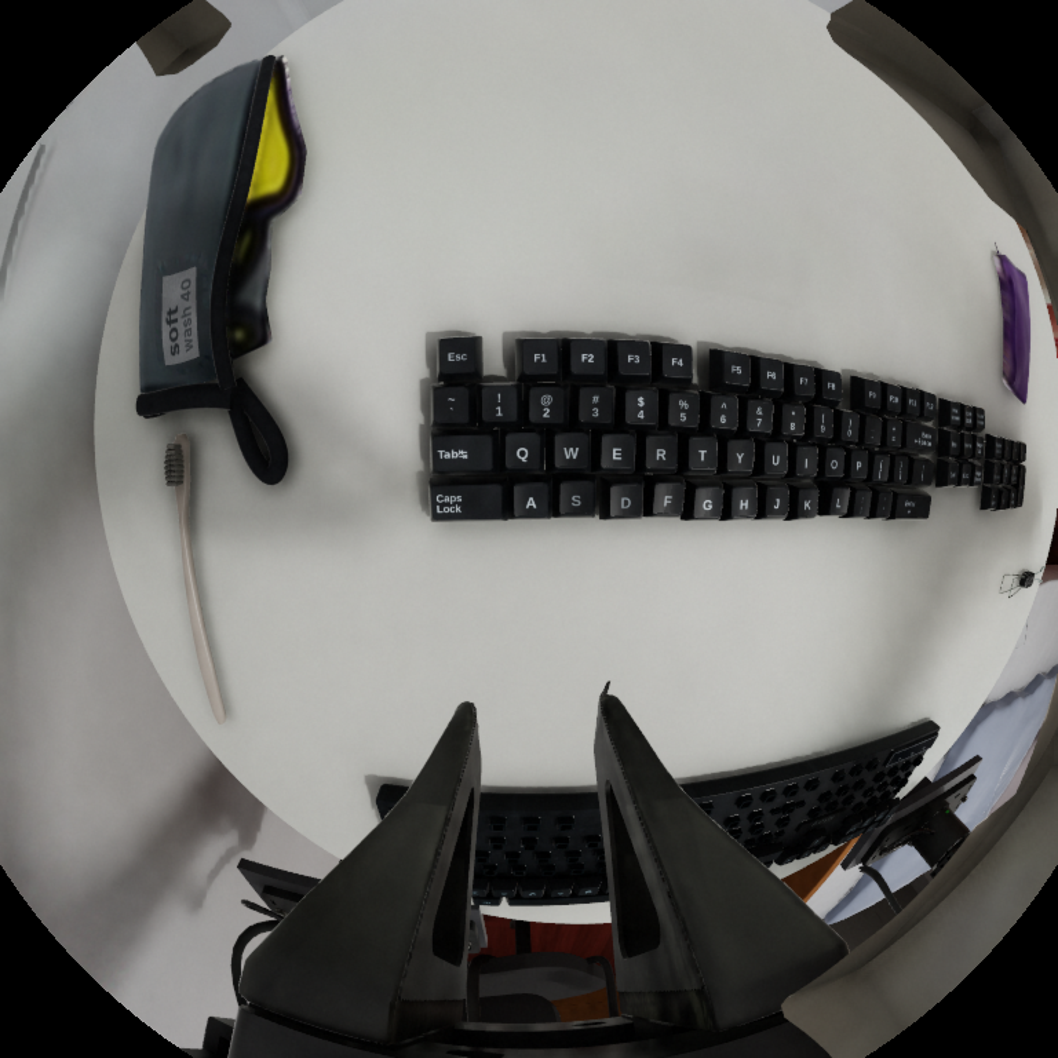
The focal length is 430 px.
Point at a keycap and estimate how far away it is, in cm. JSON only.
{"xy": [594, 409], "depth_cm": 15.7}
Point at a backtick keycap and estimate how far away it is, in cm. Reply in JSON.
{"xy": [447, 407], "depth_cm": 15.5}
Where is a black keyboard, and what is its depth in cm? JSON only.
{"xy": [784, 802], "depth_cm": 21.8}
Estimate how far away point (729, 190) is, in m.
0.144
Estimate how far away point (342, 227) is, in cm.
14.4
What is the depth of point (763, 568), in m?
0.188
